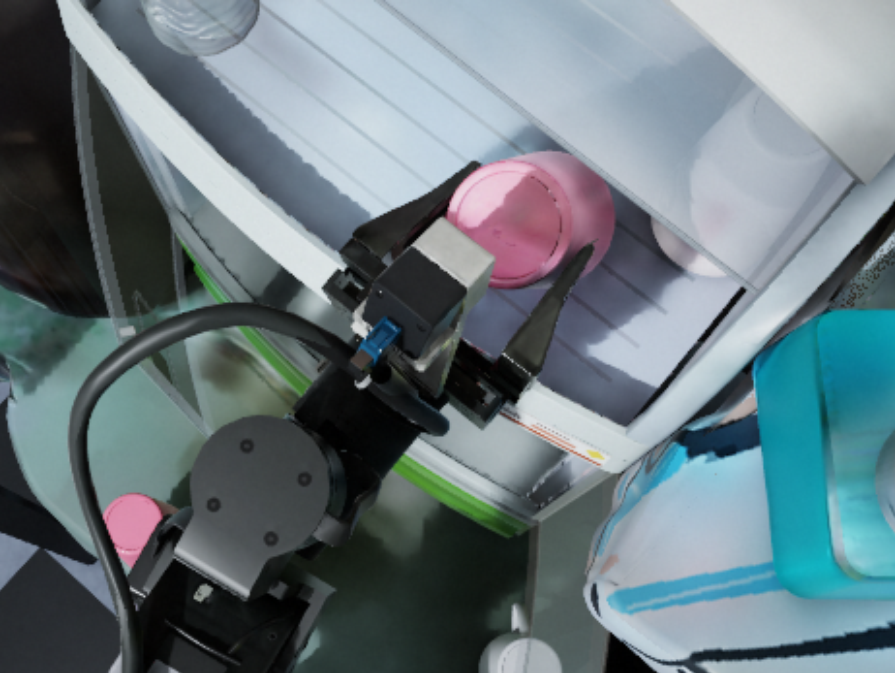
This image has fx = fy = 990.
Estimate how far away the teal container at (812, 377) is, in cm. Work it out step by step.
Real size ≈ 12.4 cm
Edges: (860, 308), (860, 599)
Size in the image = 599 - 308 = 291 px
Depth = focal length · real size / size in the image = 990 · 12.4 / 291 = 42.2 cm
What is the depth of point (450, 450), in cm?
92.9
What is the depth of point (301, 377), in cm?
101.1
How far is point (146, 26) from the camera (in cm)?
66.9
